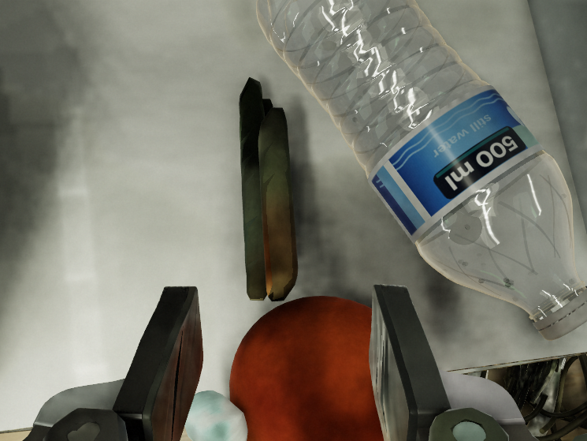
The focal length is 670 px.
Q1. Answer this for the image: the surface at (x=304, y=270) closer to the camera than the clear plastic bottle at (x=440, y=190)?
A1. no

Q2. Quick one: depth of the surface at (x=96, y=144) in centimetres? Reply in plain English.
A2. The camera is separated from the surface at (x=96, y=144) by 31.6 cm.

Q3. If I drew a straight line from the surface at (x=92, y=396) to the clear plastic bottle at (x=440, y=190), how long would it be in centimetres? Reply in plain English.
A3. The distance of the surface at (x=92, y=396) from the clear plastic bottle at (x=440, y=190) is about 17.3 cm.

